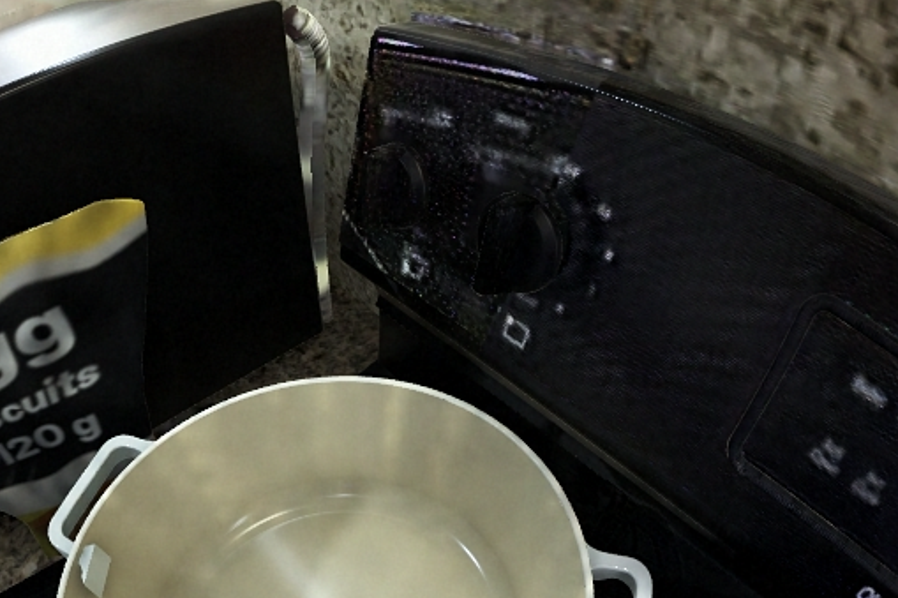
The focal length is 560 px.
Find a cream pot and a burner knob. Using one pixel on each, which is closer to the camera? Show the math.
Cream pot: at (464, 545), depth ≈ 33.4 cm
Burner knob: at (533, 231), depth ≈ 21.4 cm
Comparison: 21.4 < 33.4
Closer to the camera: burner knob
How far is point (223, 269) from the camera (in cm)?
46.1
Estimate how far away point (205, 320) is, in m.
0.475
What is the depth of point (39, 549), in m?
0.408
